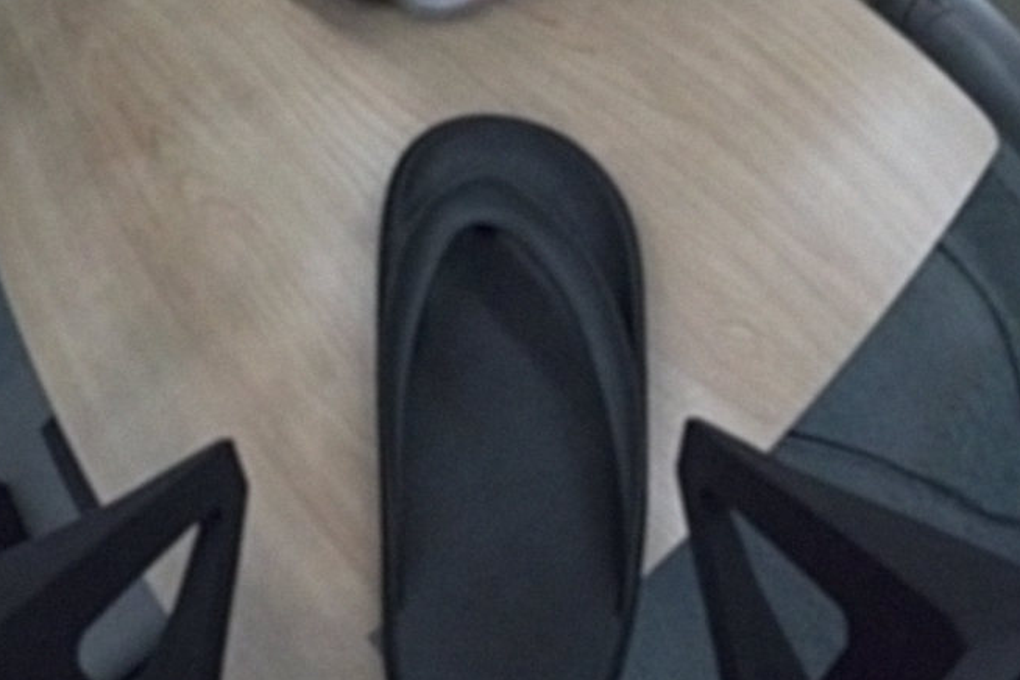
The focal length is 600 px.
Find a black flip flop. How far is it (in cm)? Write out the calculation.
Pixel: (518, 538)
Edge pixels: (377, 451), (648, 451)
Apparent span = 648 - 377 = 271 px
Physical span: about 9.1 cm
Depth = focal length * physical span / apparent span = 600 * 9.1 / 271 = 20.1 cm
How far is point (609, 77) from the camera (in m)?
0.294
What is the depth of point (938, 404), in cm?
87.1
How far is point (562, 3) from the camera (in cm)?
31.1
